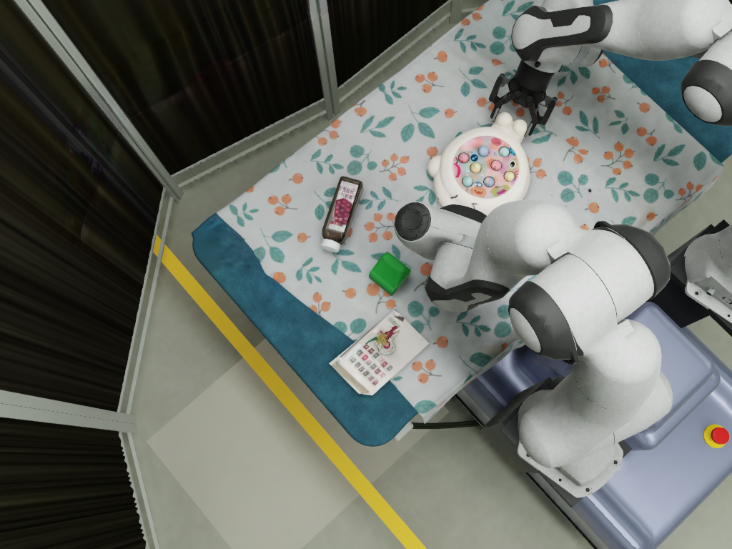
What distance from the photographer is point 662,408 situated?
3.946 feet

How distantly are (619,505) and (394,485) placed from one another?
668 mm

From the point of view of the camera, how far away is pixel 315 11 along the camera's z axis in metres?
1.96

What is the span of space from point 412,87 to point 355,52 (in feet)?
2.02

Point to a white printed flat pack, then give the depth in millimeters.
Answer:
[358, 367], 1609 millimeters

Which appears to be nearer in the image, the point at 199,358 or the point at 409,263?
the point at 409,263

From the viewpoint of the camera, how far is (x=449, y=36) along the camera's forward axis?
1.80m

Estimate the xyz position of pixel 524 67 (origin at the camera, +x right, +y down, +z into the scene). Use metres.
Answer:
(0.329, -0.430, 1.584)

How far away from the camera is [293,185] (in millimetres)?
1717

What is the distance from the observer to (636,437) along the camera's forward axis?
5.411 ft

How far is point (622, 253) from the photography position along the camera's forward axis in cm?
95.9

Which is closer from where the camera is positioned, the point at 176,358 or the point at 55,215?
the point at 55,215

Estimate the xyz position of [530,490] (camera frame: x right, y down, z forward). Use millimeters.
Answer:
(490, 641, 2265)

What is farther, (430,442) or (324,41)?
(430,442)

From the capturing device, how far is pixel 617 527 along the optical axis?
1.87 m

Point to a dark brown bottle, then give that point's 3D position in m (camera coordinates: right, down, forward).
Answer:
[349,192], at (-0.037, -0.178, 1.661)

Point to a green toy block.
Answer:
(391,276)

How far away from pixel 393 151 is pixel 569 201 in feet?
1.34

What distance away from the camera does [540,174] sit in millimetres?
1709

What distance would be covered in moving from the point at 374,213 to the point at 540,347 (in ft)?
2.60
